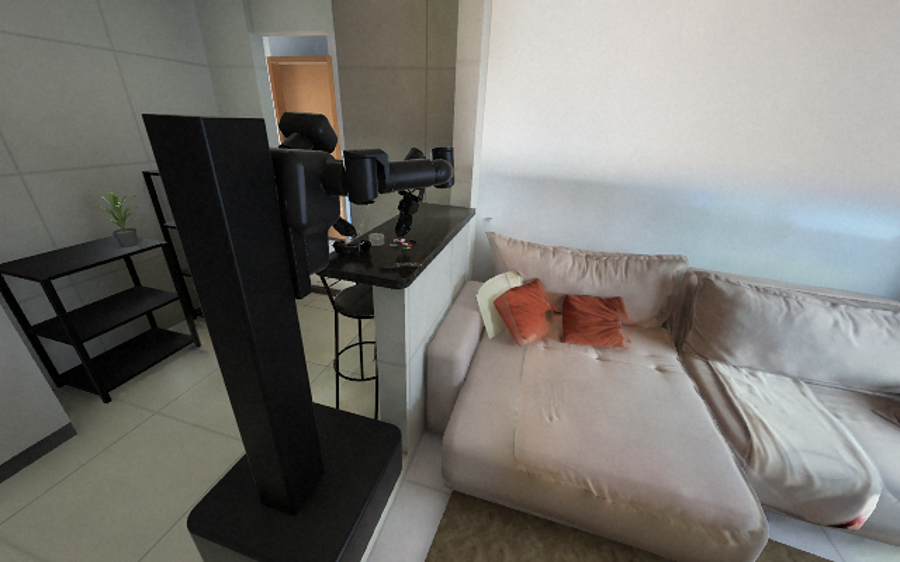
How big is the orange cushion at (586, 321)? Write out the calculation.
Physical size ≈ 36.0 cm
Edges: (562, 321), (621, 321)
Size in the image = 621 - 562 = 59 px
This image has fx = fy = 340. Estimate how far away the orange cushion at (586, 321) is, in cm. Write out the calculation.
Distance from the camera = focal length × physical size / size in the image = 340 × 36.0 / 59 = 207.5 cm
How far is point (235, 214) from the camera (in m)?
0.759
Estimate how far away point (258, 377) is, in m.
0.918
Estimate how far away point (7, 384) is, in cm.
151.7
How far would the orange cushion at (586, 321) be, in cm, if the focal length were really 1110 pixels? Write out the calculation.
Distance from the camera = focal length × physical size / size in the image = 1110 × 36.0 / 59 = 677.3 cm
